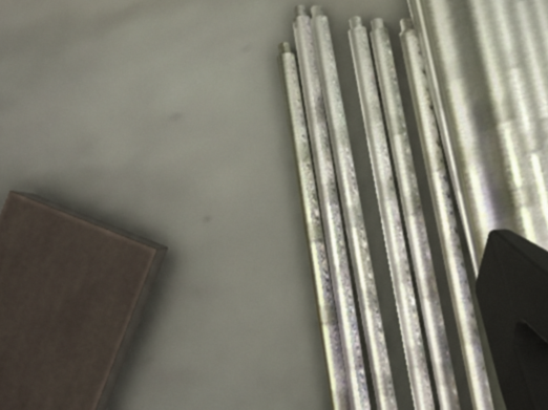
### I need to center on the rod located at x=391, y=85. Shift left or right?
Right.

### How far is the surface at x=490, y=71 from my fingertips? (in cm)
20.5 centimetres.

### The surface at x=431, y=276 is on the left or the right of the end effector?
Right.

